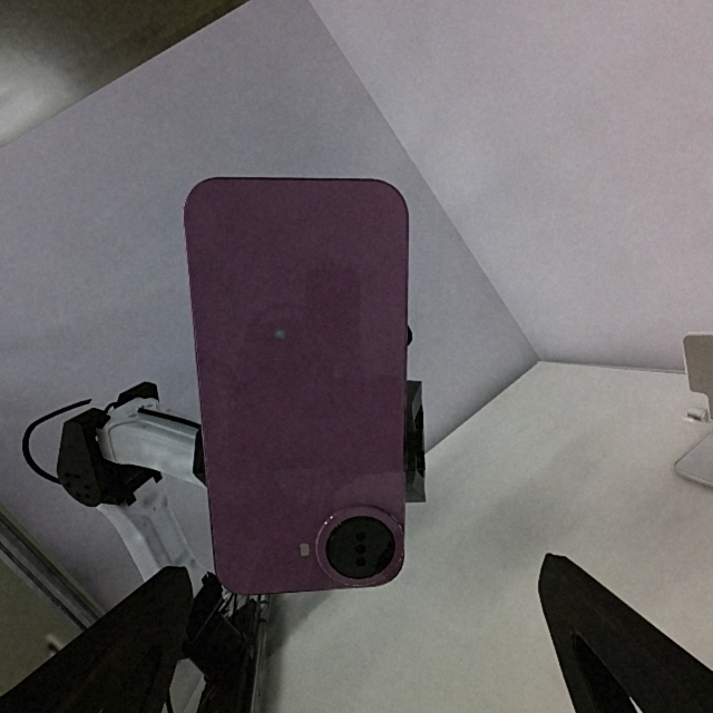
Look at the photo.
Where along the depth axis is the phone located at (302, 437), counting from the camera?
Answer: 12 centimeters
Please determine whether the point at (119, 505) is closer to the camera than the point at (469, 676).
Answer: nope
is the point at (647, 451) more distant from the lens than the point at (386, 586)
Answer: nope
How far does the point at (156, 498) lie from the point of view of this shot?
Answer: 43 centimeters
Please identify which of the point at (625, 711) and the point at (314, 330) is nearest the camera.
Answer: the point at (625, 711)
